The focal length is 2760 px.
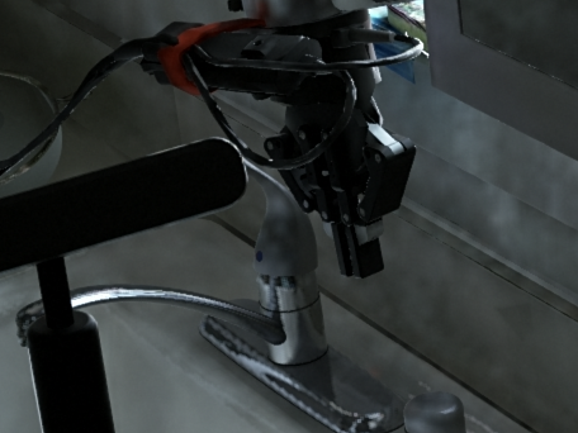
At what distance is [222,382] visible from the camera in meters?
2.079

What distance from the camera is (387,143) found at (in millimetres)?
1779

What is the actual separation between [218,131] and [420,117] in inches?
15.21

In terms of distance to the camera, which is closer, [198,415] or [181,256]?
[198,415]

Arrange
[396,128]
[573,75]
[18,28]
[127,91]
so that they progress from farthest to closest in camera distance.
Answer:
[18,28] > [127,91] > [396,128] > [573,75]

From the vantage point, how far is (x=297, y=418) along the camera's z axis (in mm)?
2005

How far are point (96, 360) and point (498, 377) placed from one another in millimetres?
909

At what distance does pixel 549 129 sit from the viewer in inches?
48.27

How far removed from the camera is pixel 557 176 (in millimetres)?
1866

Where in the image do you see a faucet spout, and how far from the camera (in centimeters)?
(218,307), 198.0 centimeters

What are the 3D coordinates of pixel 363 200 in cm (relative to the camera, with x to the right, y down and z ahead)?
(4.8, -1.0, 180.1)

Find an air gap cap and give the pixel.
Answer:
[422, 429]

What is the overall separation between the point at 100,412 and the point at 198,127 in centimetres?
126.1

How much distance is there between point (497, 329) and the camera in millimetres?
2012

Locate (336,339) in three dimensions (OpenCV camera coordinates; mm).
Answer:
(36, 94, 2108)

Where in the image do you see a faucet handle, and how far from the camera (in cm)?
(283, 244), 201.4 cm

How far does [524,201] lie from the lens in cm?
191.8

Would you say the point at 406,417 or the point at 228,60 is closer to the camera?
the point at 228,60

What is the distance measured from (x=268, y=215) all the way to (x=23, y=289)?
12.25 inches

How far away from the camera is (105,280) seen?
89.09 inches
